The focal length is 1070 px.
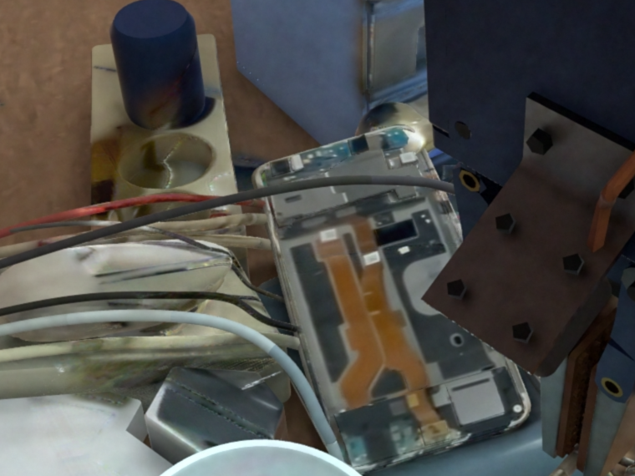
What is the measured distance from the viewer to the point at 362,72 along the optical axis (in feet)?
1.657

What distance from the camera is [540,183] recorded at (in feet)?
0.701

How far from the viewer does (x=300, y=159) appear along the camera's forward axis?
481mm

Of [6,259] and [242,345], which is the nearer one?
[6,259]

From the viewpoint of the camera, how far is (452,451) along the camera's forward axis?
402 mm

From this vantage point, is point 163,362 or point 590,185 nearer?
point 590,185

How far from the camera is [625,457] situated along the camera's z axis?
16.55 inches

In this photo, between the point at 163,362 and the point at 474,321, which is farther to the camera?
the point at 163,362

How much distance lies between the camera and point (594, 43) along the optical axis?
0.186m

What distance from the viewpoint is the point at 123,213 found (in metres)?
0.488

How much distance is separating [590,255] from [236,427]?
22.4 cm

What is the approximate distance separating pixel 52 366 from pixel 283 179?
13.0 cm

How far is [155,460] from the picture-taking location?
40.6 centimetres

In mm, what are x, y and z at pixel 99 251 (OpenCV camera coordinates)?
(-90, 6, 440)

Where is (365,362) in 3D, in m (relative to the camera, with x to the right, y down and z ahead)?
(0.019, 0.049, 0.423)

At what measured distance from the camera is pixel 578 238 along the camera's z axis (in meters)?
0.207

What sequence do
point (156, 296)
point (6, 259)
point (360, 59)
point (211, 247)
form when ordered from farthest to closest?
point (360, 59), point (211, 247), point (156, 296), point (6, 259)

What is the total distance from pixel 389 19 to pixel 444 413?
18.6cm

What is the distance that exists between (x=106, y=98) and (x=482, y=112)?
1.161 feet

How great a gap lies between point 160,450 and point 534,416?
0.143 metres

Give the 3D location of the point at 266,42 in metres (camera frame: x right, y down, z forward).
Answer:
(-0.028, -0.104, 0.577)

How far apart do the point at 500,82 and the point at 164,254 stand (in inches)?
9.85

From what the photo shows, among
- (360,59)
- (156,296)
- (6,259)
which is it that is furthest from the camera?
(360,59)
